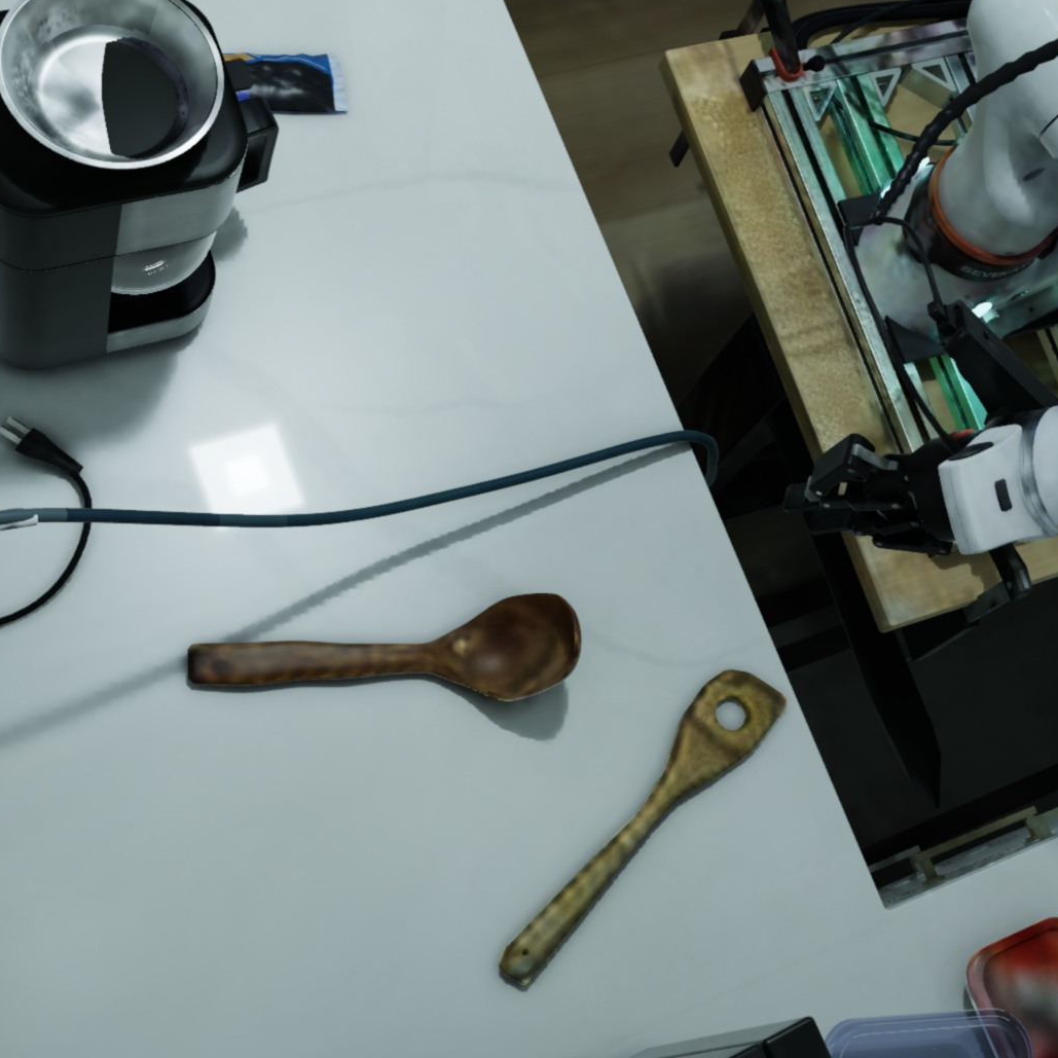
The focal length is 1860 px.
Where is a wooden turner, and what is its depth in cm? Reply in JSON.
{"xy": [761, 706], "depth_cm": 141.9}
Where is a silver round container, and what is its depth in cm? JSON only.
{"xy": [69, 46], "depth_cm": 116.0}
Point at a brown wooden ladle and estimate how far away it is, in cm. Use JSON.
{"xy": [533, 642], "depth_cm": 136.9}
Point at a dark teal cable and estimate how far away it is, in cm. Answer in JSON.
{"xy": [10, 515], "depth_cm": 109.4}
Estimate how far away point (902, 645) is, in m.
1.893
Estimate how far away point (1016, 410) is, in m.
1.310
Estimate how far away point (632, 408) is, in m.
1.477
